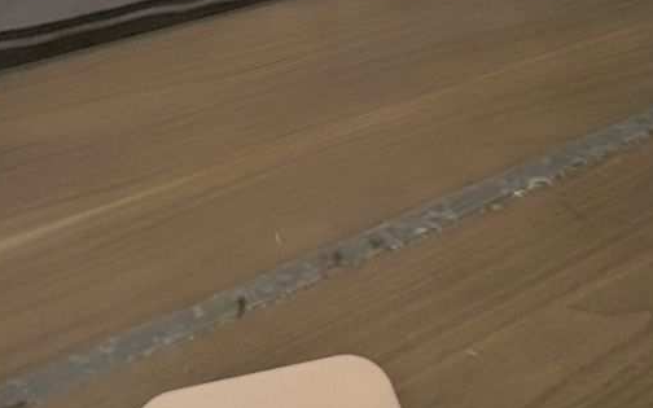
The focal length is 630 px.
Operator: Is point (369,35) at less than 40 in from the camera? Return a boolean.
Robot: True
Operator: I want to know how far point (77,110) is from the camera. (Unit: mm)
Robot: 426 mm.
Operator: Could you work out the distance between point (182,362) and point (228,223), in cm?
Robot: 9.0 cm.
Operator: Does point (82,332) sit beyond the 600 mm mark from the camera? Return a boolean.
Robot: False
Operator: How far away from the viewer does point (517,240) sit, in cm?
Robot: 35.5 cm.
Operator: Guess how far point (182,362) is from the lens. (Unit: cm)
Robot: 29.4 cm.
